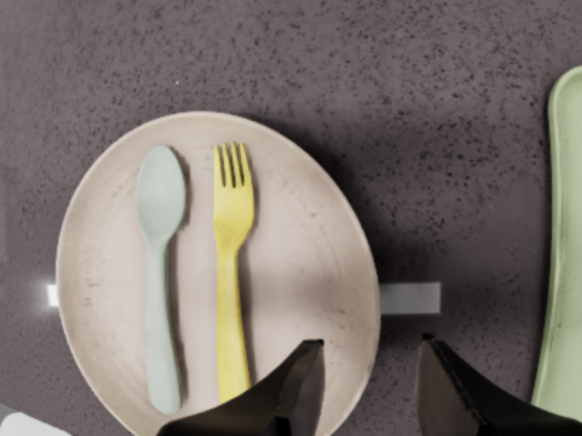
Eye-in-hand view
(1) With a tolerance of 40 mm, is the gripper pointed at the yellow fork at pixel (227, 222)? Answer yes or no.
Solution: no
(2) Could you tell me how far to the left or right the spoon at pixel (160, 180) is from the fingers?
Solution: left 115 mm
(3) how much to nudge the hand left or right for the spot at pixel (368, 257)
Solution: left 1 mm
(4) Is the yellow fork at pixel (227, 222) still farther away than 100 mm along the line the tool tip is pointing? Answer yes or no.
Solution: no
